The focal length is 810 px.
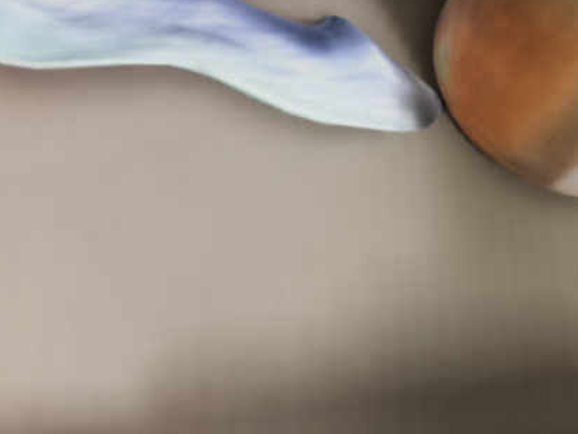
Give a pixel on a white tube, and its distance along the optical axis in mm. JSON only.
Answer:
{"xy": [334, 65], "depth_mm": 137}

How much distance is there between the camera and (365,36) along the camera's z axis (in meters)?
0.14

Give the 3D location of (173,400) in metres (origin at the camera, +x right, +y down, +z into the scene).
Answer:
(-0.017, 0.027, 0.120)

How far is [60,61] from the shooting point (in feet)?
0.41

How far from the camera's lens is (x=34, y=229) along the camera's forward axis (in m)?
0.13

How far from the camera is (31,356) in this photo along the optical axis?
0.392 feet

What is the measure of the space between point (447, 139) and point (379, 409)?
0.162ft

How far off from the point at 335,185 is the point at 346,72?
0.77 inches

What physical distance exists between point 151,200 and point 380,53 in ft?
0.16

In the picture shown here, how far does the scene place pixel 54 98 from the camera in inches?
5.32

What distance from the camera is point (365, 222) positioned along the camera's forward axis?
13.5cm

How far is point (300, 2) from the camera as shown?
150mm

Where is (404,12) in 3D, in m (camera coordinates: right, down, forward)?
(0.022, -0.039, 0.153)

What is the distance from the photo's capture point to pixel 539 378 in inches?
5.11
